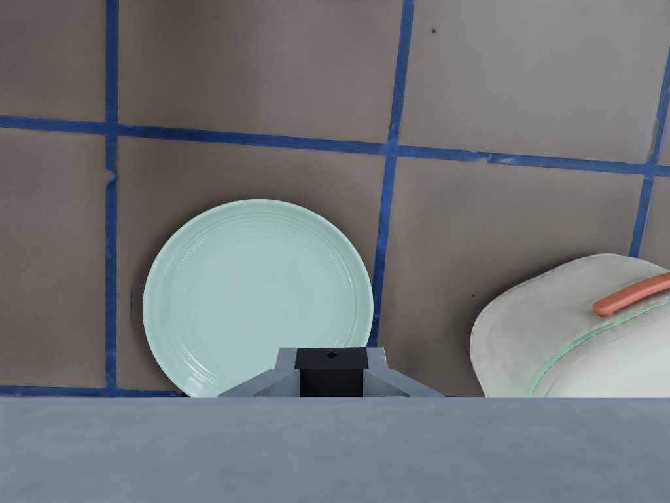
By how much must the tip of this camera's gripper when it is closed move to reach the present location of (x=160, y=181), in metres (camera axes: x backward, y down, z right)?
(-0.339, -0.093, -0.148)

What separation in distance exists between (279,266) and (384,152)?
137 mm

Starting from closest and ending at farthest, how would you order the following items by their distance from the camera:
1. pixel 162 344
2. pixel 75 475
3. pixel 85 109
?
pixel 75 475 < pixel 85 109 < pixel 162 344

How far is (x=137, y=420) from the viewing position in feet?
0.35

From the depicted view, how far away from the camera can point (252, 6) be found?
0.48 metres

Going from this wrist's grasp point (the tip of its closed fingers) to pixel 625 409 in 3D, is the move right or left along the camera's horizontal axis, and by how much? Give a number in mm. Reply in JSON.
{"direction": "right", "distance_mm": 55}

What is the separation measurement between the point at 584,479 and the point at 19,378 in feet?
1.82

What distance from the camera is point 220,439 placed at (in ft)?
0.33

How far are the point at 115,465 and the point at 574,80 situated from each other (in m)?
0.53

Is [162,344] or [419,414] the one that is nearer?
[419,414]

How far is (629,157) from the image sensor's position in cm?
54.9

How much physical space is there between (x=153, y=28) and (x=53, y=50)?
81 millimetres

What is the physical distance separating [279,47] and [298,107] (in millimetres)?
50

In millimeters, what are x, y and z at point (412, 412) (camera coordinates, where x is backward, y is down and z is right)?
(-109, 29, 14)

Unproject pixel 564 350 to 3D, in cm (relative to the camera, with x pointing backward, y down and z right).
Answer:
(-41.5, 6.9, 16.0)

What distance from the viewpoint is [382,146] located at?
20.58 inches

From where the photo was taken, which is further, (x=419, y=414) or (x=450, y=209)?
(x=450, y=209)

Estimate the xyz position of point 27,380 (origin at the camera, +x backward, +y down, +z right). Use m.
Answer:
(-0.538, 0.116, -0.277)

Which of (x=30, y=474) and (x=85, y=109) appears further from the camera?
(x=85, y=109)

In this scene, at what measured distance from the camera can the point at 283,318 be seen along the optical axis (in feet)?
1.78

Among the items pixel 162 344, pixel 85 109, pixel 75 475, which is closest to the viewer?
pixel 75 475

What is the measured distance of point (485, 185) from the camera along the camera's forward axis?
541 millimetres

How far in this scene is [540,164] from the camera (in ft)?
1.78

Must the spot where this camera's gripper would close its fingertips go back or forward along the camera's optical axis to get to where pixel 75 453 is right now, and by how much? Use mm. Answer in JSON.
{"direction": "back", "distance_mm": 74}

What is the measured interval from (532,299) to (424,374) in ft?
0.45

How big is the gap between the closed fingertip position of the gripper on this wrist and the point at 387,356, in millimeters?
408

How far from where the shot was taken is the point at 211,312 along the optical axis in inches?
20.98
